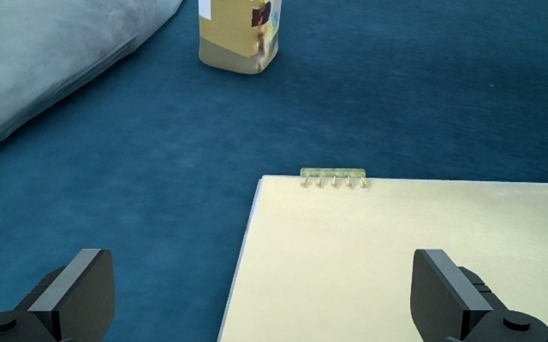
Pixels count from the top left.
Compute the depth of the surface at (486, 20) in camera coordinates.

roughly 53.3cm

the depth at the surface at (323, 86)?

roughly 41.4cm

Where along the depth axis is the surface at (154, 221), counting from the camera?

roughly 29.0cm

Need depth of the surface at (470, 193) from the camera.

roughly 30.9cm

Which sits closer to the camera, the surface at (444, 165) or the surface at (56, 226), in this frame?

the surface at (56, 226)

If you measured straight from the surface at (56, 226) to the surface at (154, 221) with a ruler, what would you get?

roughly 5.3cm

